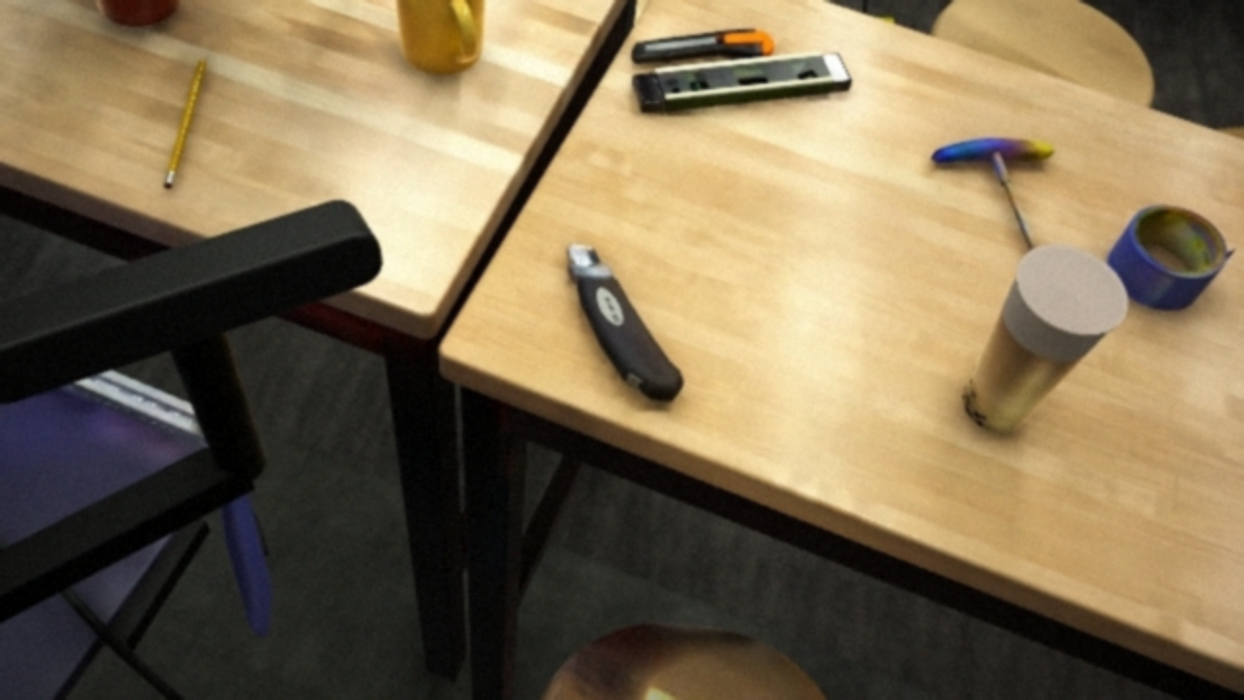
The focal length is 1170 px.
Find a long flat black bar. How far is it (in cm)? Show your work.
Location: (671, 84)
Endpoints: (633, 93), (845, 69)
Apparent size = √((845 − 633)² + (93 − 69)²) = 213 px
Physical size ≈ 22.3 cm
Depth = focal length × physical size ÷ apparent size = 1170 × 22.3 ÷ 213 = 122.5 cm
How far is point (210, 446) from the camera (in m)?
0.592
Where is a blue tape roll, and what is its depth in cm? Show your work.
Location: (1174, 232)
Endpoints: (1133, 301), (1199, 214)
Apparent size = √((1199 − 1133)² + (301 − 214)²) = 109 px
Physical size ≈ 10.1 cm
Depth = focal length × physical size ÷ apparent size = 1170 × 10.1 ÷ 109 = 108.4 cm
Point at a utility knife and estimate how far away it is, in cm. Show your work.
Location: (642, 55)
Endpoints: (632, 49), (773, 42)
Apparent size = √((773 − 632)² + (49 − 42)²) = 141 px
Physical size ≈ 15.0 cm
Depth = focal length × physical size ÷ apparent size = 1170 × 15.0 ÷ 141 = 124.5 cm
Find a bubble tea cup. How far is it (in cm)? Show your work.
Location: (1031, 321)
Endpoints: (1003, 306), (1070, 371)
Apparent size = √((1070 − 1003)² + (371 − 306)²) = 93 px
Physical size ≈ 7.2 cm
Depth = focal length × physical size ÷ apparent size = 1170 × 7.2 ÷ 93 = 90.6 cm
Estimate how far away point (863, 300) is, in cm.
104.7
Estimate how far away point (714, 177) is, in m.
1.115
